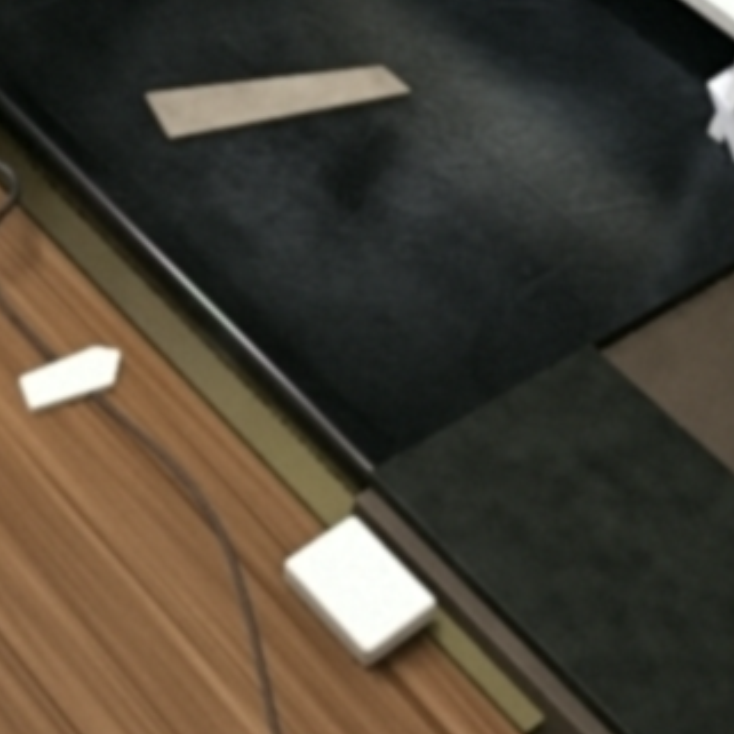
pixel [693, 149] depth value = 128.8 centimetres.
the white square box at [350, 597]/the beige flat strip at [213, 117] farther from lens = The beige flat strip.
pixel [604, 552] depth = 103.4 centimetres.
